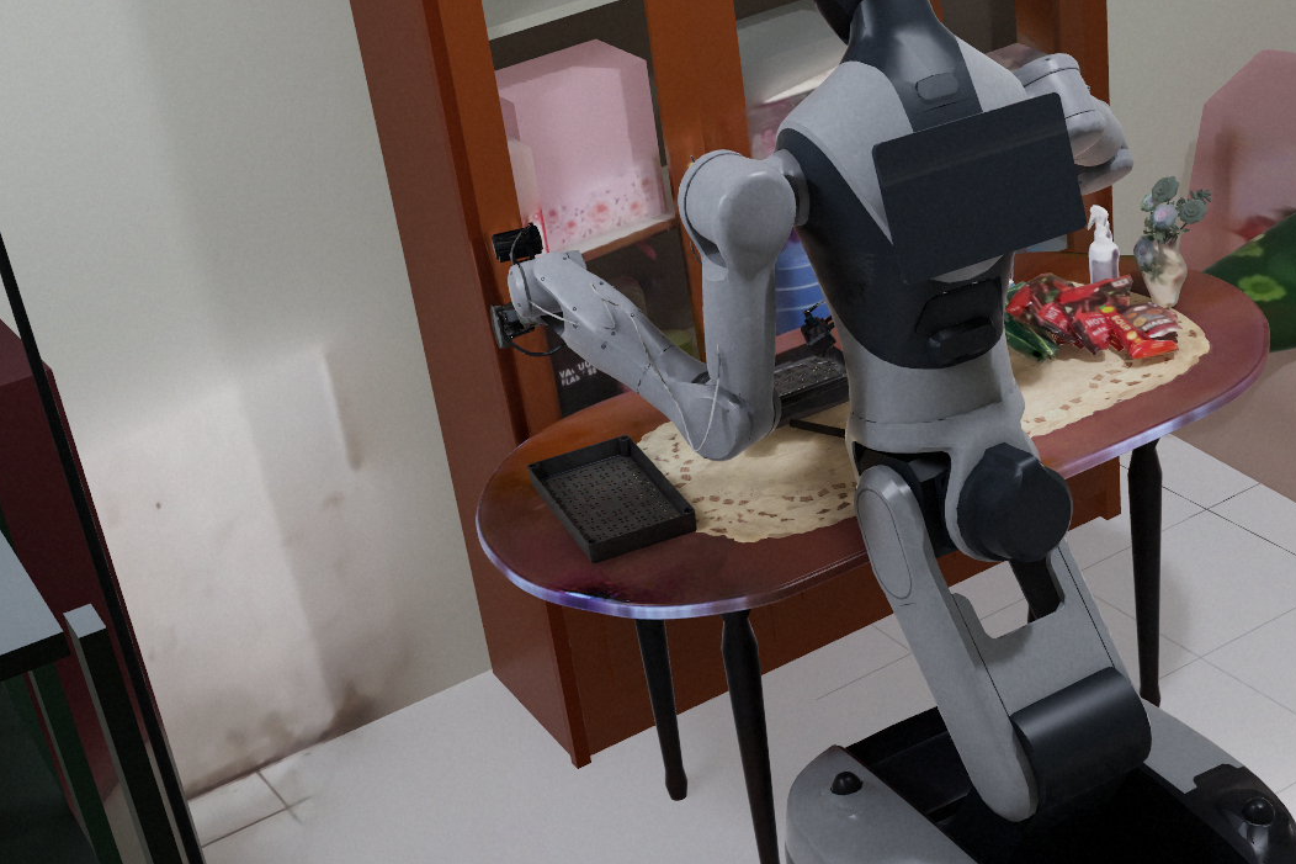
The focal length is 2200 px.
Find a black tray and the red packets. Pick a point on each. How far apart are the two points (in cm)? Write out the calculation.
Black tray: at (627, 542), depth ≈ 315.9 cm
Red packets: at (1073, 323), depth ≈ 349.3 cm
Difference in the image plane ≈ 78.0 cm
Depth difference = 349.3 - 315.9 = 33.4 cm
Total distance = √(difference in the image plane² + depth difference²) = √(78.0² + 33.4²) = 84.9 cm
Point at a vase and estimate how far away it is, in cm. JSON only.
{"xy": [1157, 260], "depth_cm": 356.6}
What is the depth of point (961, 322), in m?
2.824
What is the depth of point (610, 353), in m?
2.887
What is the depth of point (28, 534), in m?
2.865
